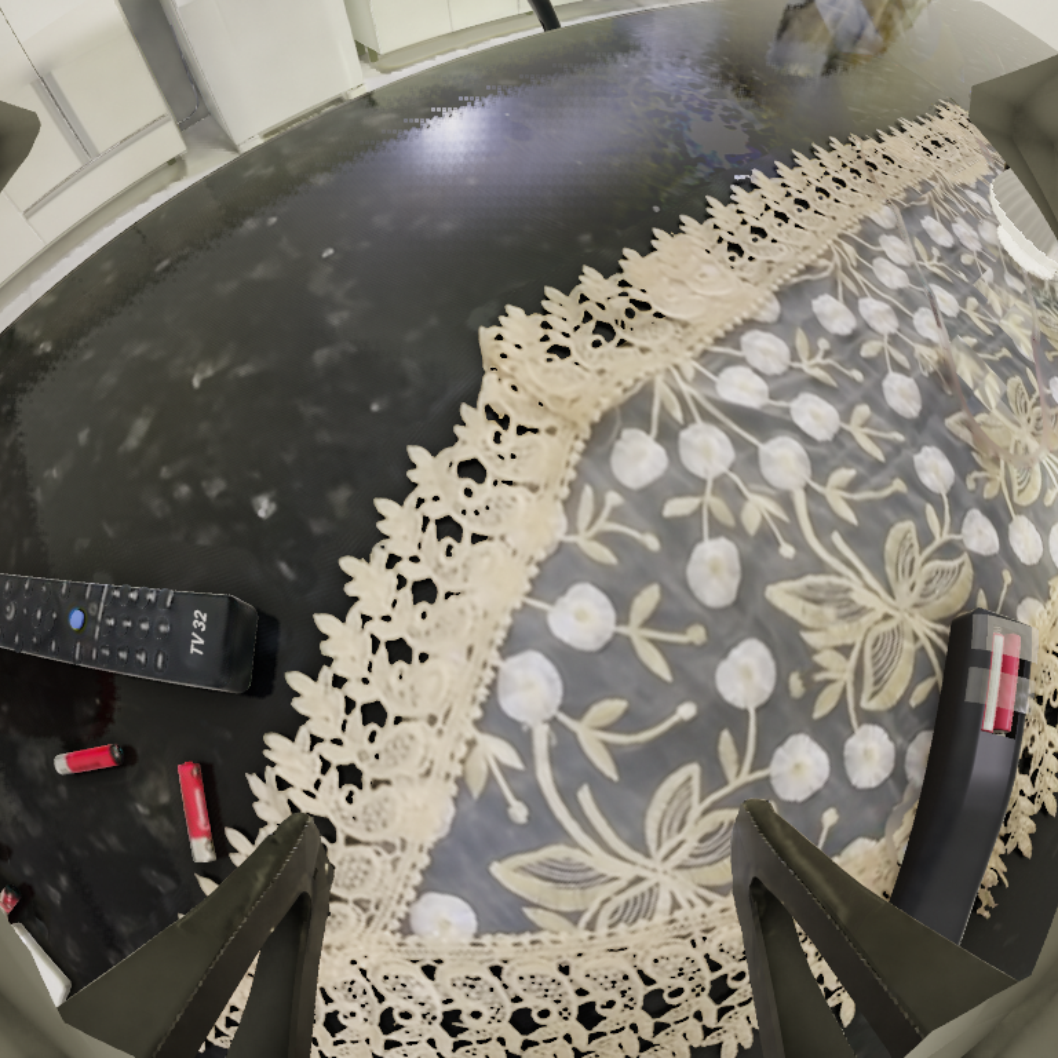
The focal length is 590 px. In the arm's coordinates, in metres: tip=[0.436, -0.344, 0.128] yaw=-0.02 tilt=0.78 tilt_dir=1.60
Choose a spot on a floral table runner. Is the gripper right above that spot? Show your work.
Floral table runner: pixel (641, 683)
Where the gripper would land: (541, 786)
Gap right in the image: about 0.040 m
Gap up in the image: about 0.038 m
Image right, in the arm's axes = (cos(yaw), sin(yaw)) = (cos(-0.02), sin(-0.02)) = (1.000, -0.020)
Image up, in the arm's axes = (-sin(yaw), cos(yaw)) = (0.020, 1.000)
Move = gap right * image right + gap up * image up = 0.040 * (1.000, -0.020) + 0.038 * (0.020, 1.000) = (0.041, 0.037) m
Target = tip + move = (0.436, -0.344) + (0.041, 0.037) = (0.477, -0.307) m
Length of the move = sqrt(0.041^2 + 0.037^2) = 0.055 m
Lined up (within 0.02 m)? 0.055 >= 0.02, so no
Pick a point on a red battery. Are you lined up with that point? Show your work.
Red battery: pixel (197, 799)
Where the gripper would land: (541, 786)
Gap right in the image: about -0.145 m
Gap up in the image: about -0.014 m
Image right, in the arm's axes = (cos(yaw), sin(yaw)) = (cos(-0.02), sin(-0.02)) = (1.000, -0.020)
Image up, in the arm's axes = (-sin(yaw), cos(yaw)) = (0.020, 1.000)
Move = gap right * image right + gap up * image up = -0.145 * (1.000, -0.020) + (-0.014) * (0.020, 1.000) = (-0.145, -0.011) m
Target = tip + move = (0.436, -0.344) + (-0.145, -0.011) = (0.291, -0.355) m
Length of the move = sqrt((-0.145)^2 + (-0.011)^2) = 0.145 m
Lined up (within 0.02 m)? 0.145 >= 0.02, so no
